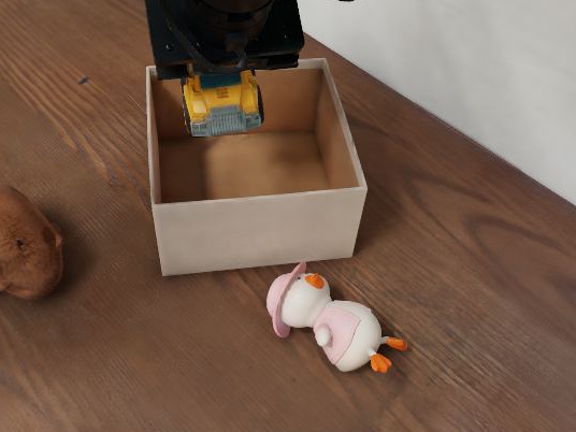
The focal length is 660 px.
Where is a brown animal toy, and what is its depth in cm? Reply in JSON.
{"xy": [27, 240], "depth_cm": 53.8}
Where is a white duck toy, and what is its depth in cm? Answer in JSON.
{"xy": [356, 347], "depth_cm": 53.2}
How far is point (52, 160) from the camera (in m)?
0.694
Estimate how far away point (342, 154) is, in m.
0.639
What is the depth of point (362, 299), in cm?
61.1
